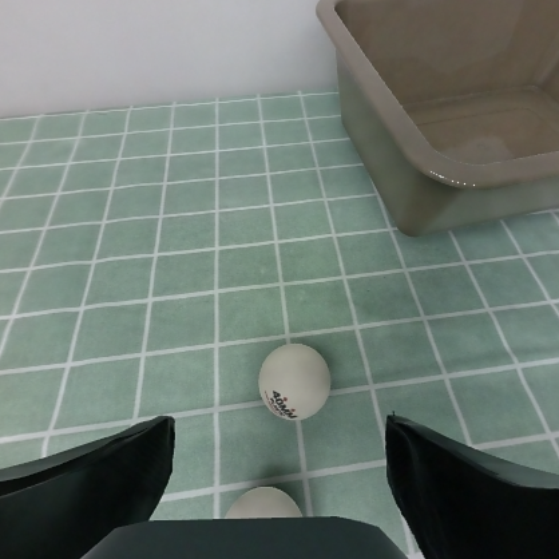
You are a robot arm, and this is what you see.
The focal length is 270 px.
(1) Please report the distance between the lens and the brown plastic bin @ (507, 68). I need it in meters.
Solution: I'd say 0.280 m.
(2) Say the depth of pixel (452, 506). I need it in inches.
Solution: About 2.3 in.
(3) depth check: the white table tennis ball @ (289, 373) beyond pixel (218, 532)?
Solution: Yes.
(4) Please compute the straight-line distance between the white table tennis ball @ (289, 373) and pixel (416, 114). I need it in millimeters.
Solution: It's about 309 mm.
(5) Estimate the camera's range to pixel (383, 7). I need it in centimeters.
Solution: Looks like 22.7 cm.
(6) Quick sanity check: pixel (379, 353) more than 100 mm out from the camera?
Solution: Yes.
